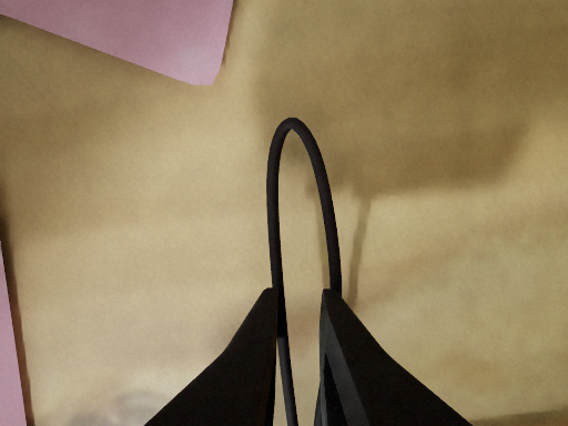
So is point 32,413 further from the camera than 40 centimetres, would you say?
No
how far is point 341,394 from point 121,112 in real life
10.0 centimetres
Calculate the distance from point 361,298 to point 231,107.
7.0 centimetres
How far does the camera sit from point 231,107?
13.9 centimetres
Depth reading at point 361,298?
14.9 centimetres
Can you see whether point 341,394 or point 161,377 is farther from the camera?
Point 161,377
Where along the depth axis is point 121,112, counting from the camera?
13.9 centimetres
